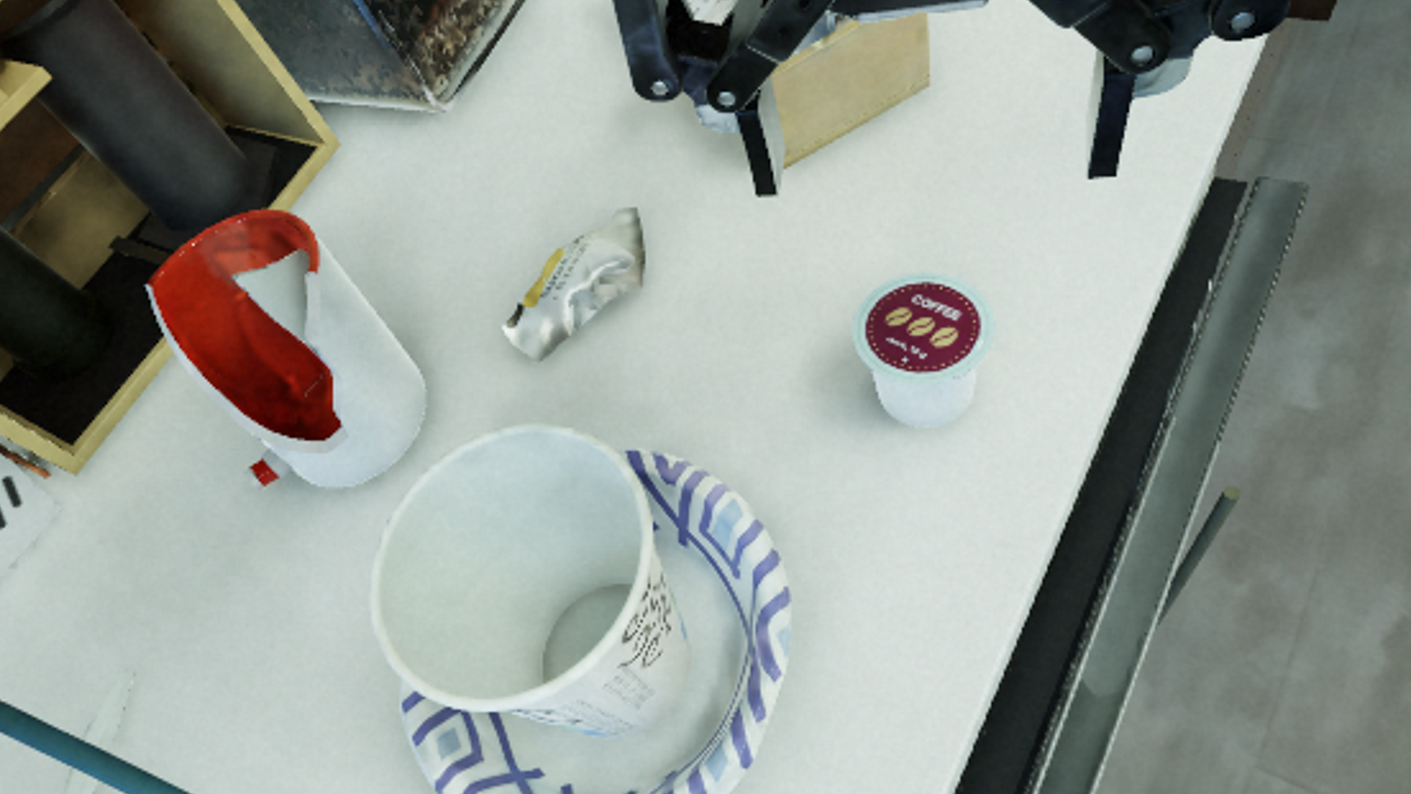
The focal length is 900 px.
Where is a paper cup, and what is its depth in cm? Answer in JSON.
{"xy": [487, 564], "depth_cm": 32.0}
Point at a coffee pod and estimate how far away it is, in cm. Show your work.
Pixel: (956, 329)
Edges: (898, 276), (963, 412)
Apparent size = sqrt((963 - 898)**2 + (412 - 276)**2) = 151 px
Physical size ~ 6.0 cm
Distance from the camera = focal length * physical size / apparent size = 900 * 6.0 / 151 = 35.8 cm
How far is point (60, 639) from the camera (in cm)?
44.8
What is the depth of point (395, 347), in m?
0.427
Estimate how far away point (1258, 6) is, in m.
0.193
